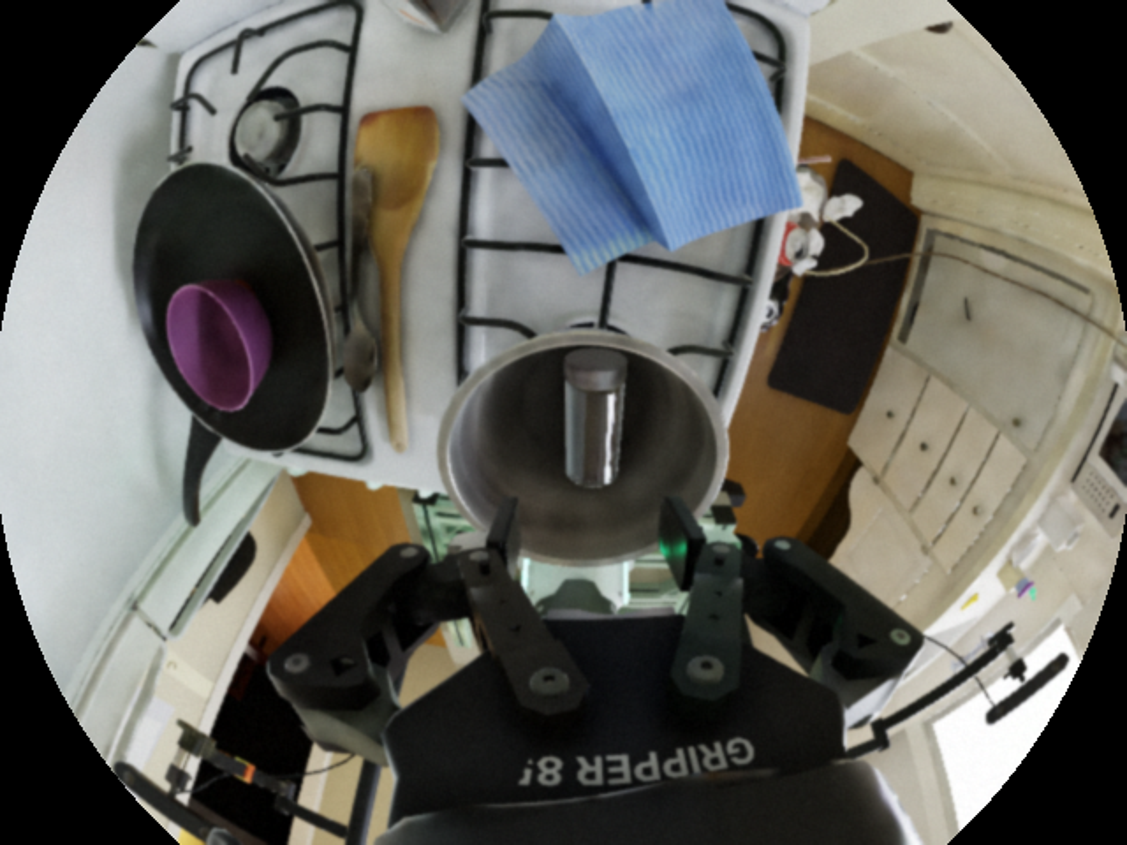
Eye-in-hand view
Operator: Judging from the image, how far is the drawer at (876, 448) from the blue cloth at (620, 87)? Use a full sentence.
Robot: The direct distance between the drawer at (876, 448) and the blue cloth at (620, 87) works out to 65.4 in.
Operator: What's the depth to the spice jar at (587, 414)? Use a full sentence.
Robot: The distance from the camera to the spice jar at (587, 414) is 10.3 in.
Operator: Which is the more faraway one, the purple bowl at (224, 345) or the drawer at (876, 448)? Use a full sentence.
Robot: Looking at the purple bowl at (224, 345) and the drawer at (876, 448), the one further back is the drawer.
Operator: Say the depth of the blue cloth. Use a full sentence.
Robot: In camera coordinates, the blue cloth has a depth of 6.2 in.
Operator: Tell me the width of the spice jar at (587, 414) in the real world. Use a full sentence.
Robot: To fit around the spice jar at (587, 414), the fingers should spread 1.5 in.
